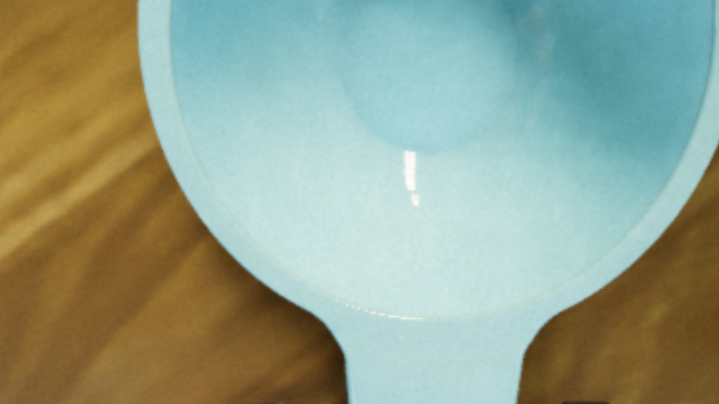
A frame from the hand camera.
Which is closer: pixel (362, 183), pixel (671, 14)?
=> pixel (671, 14)
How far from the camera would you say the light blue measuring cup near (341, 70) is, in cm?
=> 9.5
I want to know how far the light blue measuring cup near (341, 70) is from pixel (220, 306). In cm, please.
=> 4.6
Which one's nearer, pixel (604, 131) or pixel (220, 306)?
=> pixel (604, 131)
